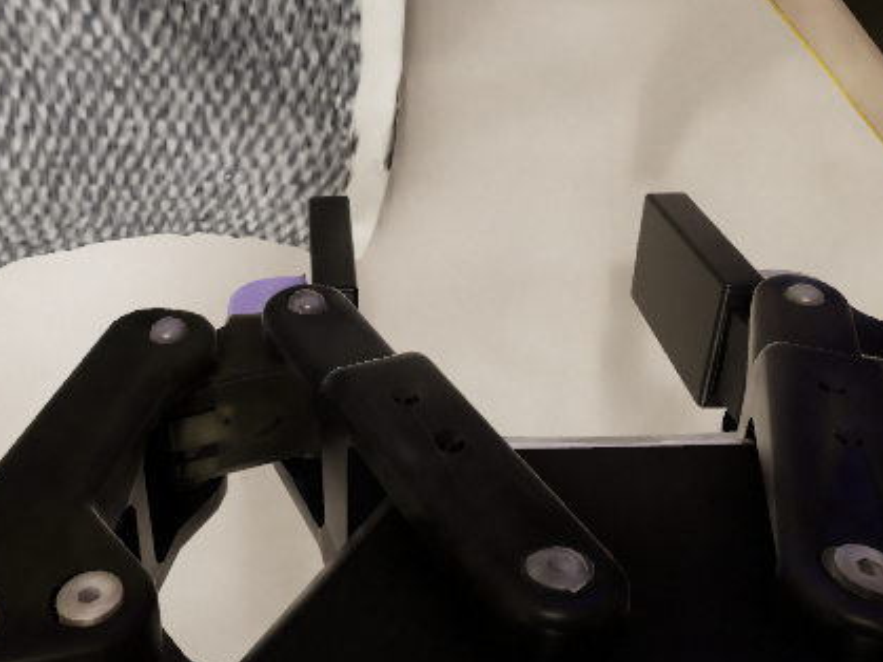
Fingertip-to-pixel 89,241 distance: 0.08 metres.
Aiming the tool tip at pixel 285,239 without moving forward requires 0.04 metres to the left and 0.01 metres down.
